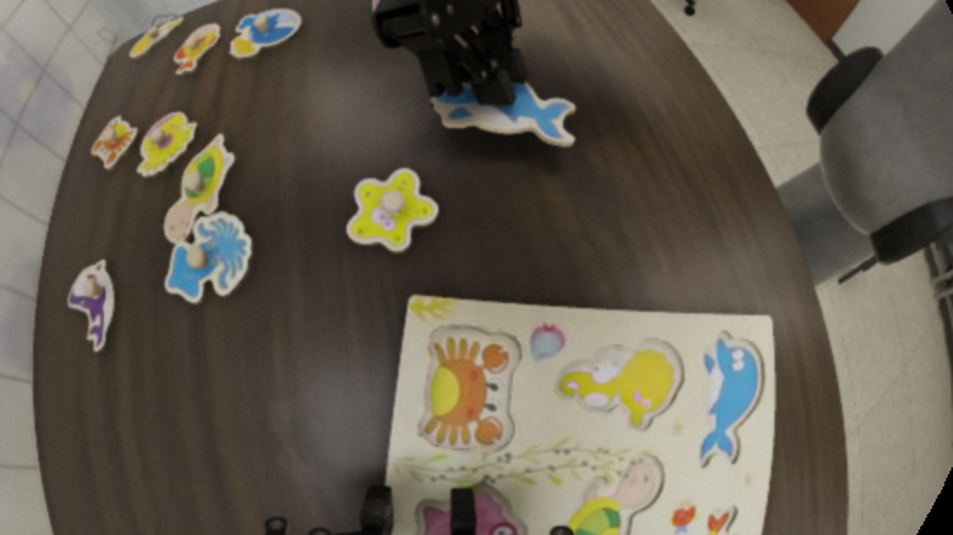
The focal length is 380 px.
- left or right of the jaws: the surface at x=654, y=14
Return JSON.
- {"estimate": "right"}
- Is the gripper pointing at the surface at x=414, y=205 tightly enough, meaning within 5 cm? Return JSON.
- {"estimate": false}
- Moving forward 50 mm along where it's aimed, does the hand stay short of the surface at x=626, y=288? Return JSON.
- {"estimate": true}
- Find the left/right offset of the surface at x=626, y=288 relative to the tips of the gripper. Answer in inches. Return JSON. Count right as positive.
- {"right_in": 4.2}
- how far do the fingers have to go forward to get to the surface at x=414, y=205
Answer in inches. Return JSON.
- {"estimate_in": 3.8}
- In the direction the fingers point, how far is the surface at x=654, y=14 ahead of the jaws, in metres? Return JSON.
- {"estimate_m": 0.188}
